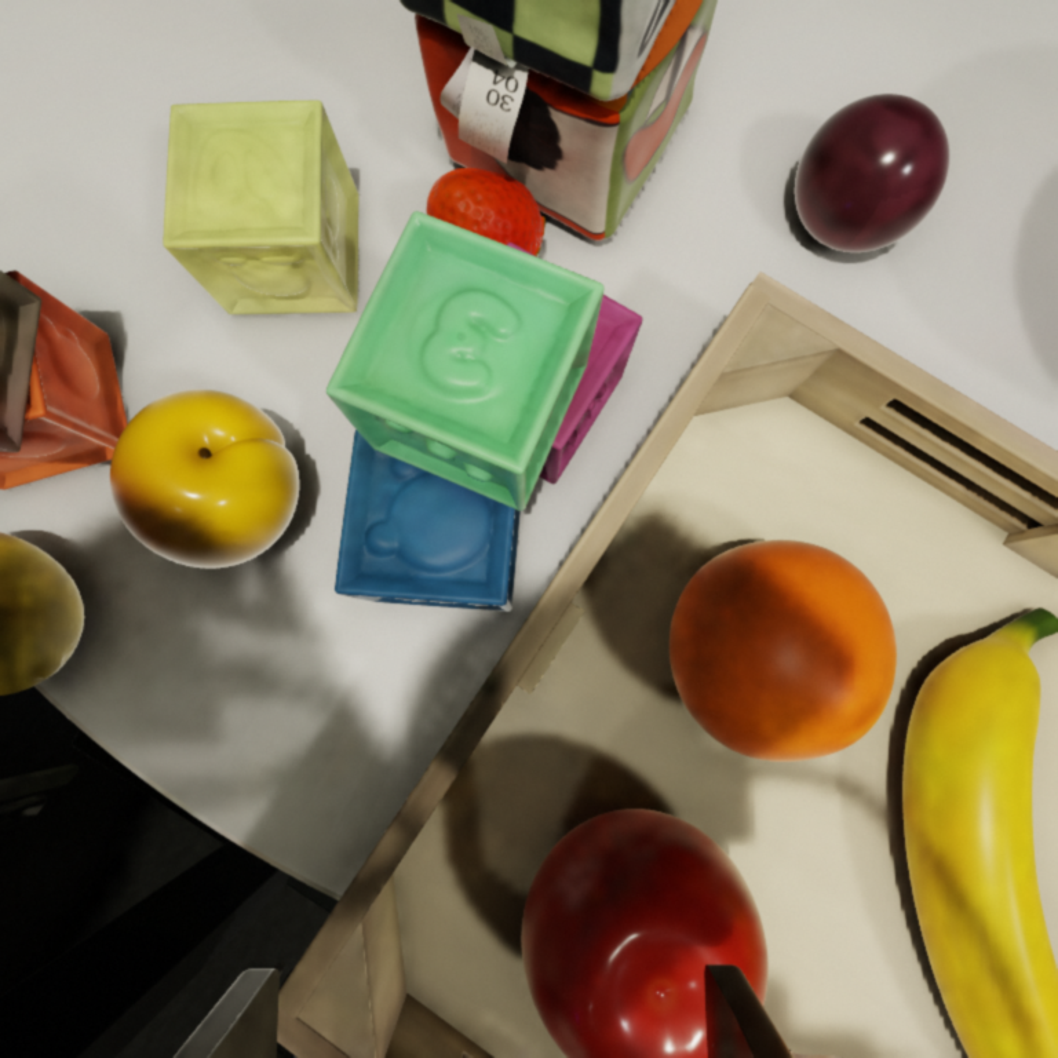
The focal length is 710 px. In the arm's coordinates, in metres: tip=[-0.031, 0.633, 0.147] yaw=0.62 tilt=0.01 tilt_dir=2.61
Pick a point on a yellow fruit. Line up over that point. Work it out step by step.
Yellow fruit: pixel (216, 503)
Going straight down, the gripper lands at: (510, 845)
Gap right in the picture ≈ -0.092 m
Gap up in the picture ≈ 0.117 m
Picture right, in the arm's axes = (cos(yaw), sin(yaw)) = (cos(0.62), sin(0.62)) = (0.814, 0.581)
Picture up, in the arm's axes = (-sin(yaw), cos(yaw)) = (-0.581, 0.814)
Move = gap right × picture right + gap up × picture up = -0.092 × (0.814, 0.581) + 0.117 × (-0.581, 0.814) = (-0.143, 0.042) m
Target = tip + move = (-0.031, 0.633) + (-0.143, 0.042) = (-0.174, 0.675) m
Length of the move = √((-0.143)² + 0.042²) = 0.149 m
Lined up already (within 0.02 m)? 0.149 ≥ 0.02, so no
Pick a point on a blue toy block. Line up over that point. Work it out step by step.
Blue toy block: pixel (400, 559)
Going straight down, the gripper lands at: (510, 845)
Gap right in the picture ≈ -0.034 m
Gap up in the picture ≈ 0.099 m
Picture right, in the arm's axes = (cos(yaw), sin(yaw)) = (cos(0.62), sin(0.62)) = (0.814, 0.581)
Picture up, in the arm's axes = (-sin(yaw), cos(yaw)) = (-0.581, 0.814)
Move = gap right × picture right + gap up × picture up = -0.034 × (0.814, 0.581) + 0.099 × (-0.581, 0.814) = (-0.085, 0.061) m
Target = tip + move = (-0.031, 0.633) + (-0.085, 0.061) = (-0.116, 0.694) m
Length of the move = √((-0.085)² + 0.061²) = 0.105 m
Lined up already (within 0.02 m)? 0.105 ≥ 0.02, so no
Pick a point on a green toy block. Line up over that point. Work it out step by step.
Green toy block: pixel (449, 296)
Going straight down, the gripper lands at: (510, 845)
Gap right in the picture ≈ -0.013 m
Gap up in the picture ≈ 0.162 m
Picture right, in the arm's axes = (cos(yaw), sin(yaw)) = (cos(0.62), sin(0.62)) = (0.814, 0.581)
Picture up, in the arm's axes = (-sin(yaw), cos(yaw)) = (-0.581, 0.814)
Move = gap right × picture right + gap up × picture up = -0.013 × (0.814, 0.581) + 0.162 × (-0.581, 0.814) = (-0.105, 0.124) m
Target = tip + move = (-0.031, 0.633) + (-0.105, 0.124) = (-0.136, 0.757) m
Length of the move = √((-0.105)² + 0.124²) = 0.162 m
Lined up already (within 0.02 m)? 0.162 ≥ 0.02, so no
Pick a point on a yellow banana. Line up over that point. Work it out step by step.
Yellow banana: pixel (952, 823)
Going straight down, the gripper lands at: (510, 845)
Gap right in the picture ≈ 0.142 m
Gap up in the picture ≈ 0.017 m
Picture right, in the arm's axes = (cos(yaw), sin(yaw)) = (cos(0.62), sin(0.62)) = (0.814, 0.581)
Picture up, in the arm's axes = (-sin(yaw), cos(yaw)) = (-0.581, 0.814)
Move = gap right × picture right + gap up × picture up = 0.142 × (0.814, 0.581) + 0.017 × (-0.581, 0.814) = (0.106, 0.096) m
Target = tip + move = (-0.031, 0.633) + (0.106, 0.096) = (0.075, 0.729) m
Length of the move = √(0.106² + 0.096²) = 0.143 m
Lined up already (within 0.02 m)? 0.143 ≥ 0.02, so no
